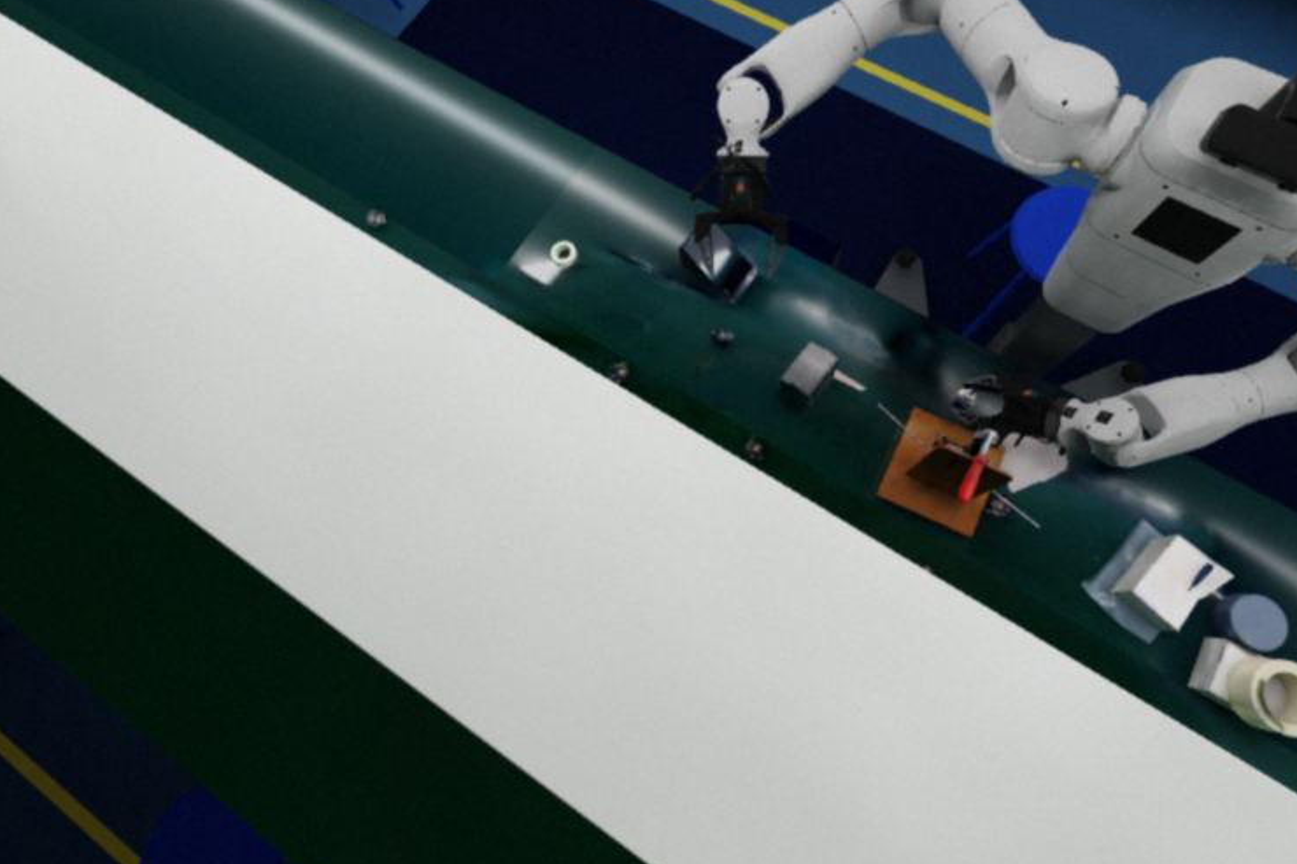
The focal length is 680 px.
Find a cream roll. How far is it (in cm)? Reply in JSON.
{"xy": [1240, 686], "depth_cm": 105.6}
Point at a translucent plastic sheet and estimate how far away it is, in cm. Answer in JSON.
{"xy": [1136, 547], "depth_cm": 120.3}
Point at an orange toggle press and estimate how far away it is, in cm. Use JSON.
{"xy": [921, 477], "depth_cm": 120.6}
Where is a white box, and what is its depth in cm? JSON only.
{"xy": [1208, 661], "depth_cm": 111.9}
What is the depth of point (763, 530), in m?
0.713
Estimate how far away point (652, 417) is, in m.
0.752
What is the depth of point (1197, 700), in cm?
113.4
